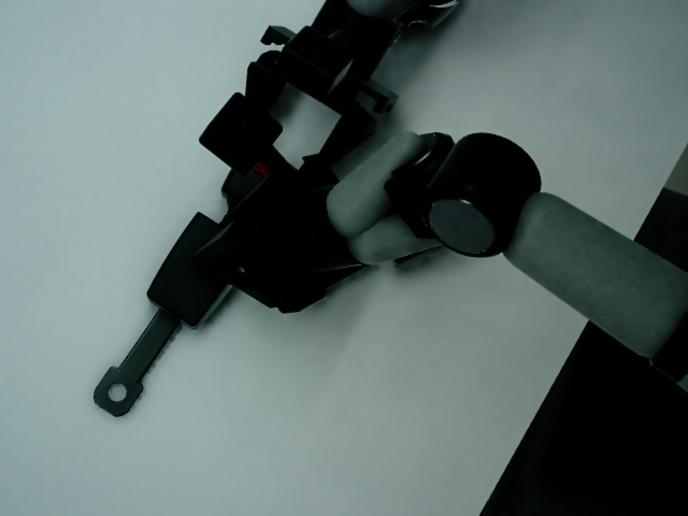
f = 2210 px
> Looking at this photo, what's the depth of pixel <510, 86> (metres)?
Approx. 1.68m.
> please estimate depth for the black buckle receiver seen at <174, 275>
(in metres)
Approx. 1.59m.
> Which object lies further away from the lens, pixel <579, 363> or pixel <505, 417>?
Pixel <579, 363>.
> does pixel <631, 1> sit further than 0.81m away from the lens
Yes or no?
Yes.
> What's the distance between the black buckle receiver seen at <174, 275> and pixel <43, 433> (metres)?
Approx. 0.15m.
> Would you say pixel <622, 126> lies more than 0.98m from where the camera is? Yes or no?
Yes.
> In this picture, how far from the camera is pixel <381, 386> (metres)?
Approx. 1.61m.
